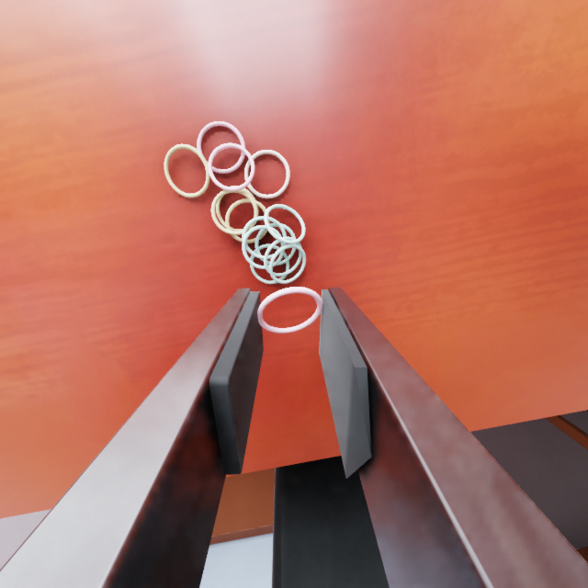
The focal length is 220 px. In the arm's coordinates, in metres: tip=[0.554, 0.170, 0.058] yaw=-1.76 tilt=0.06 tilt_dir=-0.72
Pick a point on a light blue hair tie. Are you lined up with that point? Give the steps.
Light blue hair tie: at (302, 225)
Going straight down, the gripper lands at: (287, 285)
Offset right in the image ~ 0.007 m
Offset up in the image ~ 0.031 m
Image right, in the arm's axes = (cos(yaw), sin(yaw)) = (cos(-1.76), sin(-1.76)) = (-0.188, -0.982)
Image up, in the arm's axes = (-sin(yaw), cos(yaw)) = (0.982, -0.188)
Move = offset right * image right + offset up * image up = 0.007 * (-0.188, -0.982) + 0.031 * (0.982, -0.188) = (0.029, -0.013) m
Target = tip + move = (0.554, 0.170) + (0.029, -0.013) = (0.583, 0.157) m
Length of the move = sqrt(0.029**2 + (-0.013)**2) = 0.032 m
Lined up (within 0.02 m)? 0.032 >= 0.02, so no
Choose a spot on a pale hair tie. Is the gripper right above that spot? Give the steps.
Pale hair tie: at (271, 196)
Going straight down, the gripper lands at: (287, 285)
Offset right in the image ~ -0.007 m
Offset up in the image ~ 0.044 m
Image right, in the arm's axes = (cos(yaw), sin(yaw)) = (cos(-1.76), sin(-1.76)) = (-0.188, -0.982)
Image up, in the arm's axes = (-sin(yaw), cos(yaw)) = (0.982, -0.188)
Move = offset right * image right + offset up * image up = -0.007 * (-0.188, -0.982) + 0.044 * (0.982, -0.188) = (0.045, -0.001) m
Target = tip + move = (0.554, 0.170) + (0.045, -0.001) = (0.599, 0.169) m
Length of the move = sqrt(0.045**2 + (-0.001)**2) = 0.045 m
Lined up (within 0.02 m)? 0.045 >= 0.02, so no
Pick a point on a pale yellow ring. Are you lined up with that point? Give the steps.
Pale yellow ring: at (206, 164)
Going straight down, the gripper lands at: (287, 285)
Offset right in the image ~ -0.035 m
Offset up in the image ~ 0.056 m
Image right, in the arm's axes = (cos(yaw), sin(yaw)) = (cos(-1.76), sin(-1.76)) = (-0.188, -0.982)
Image up, in the arm's axes = (-sin(yaw), cos(yaw)) = (0.982, -0.188)
Move = offset right * image right + offset up * image up = -0.035 * (-0.188, -0.982) + 0.056 * (0.982, -0.188) = (0.062, 0.024) m
Target = tip + move = (0.554, 0.170) + (0.062, 0.024) = (0.616, 0.194) m
Length of the move = sqrt(0.062**2 + 0.024**2) = 0.066 m
Lined up (within 0.02 m)? 0.066 >= 0.02, so no
